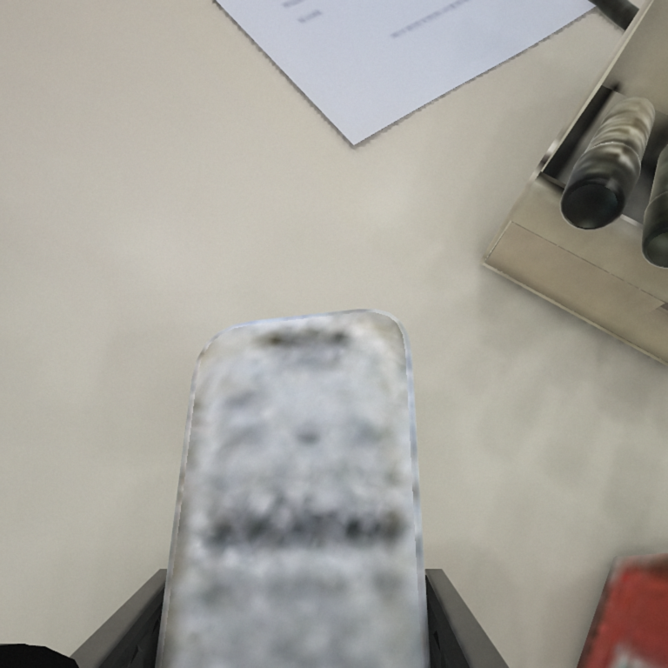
The remaining forward travel before the fingers are even with the mottled marker at (622,136) is 4.8 cm.
The lateral move that lines the hand up with the mottled marker at (622,136) is 11.4 cm to the right.
In the wrist camera frame, the gripper points at the mottled marker at (622,136) by going up.
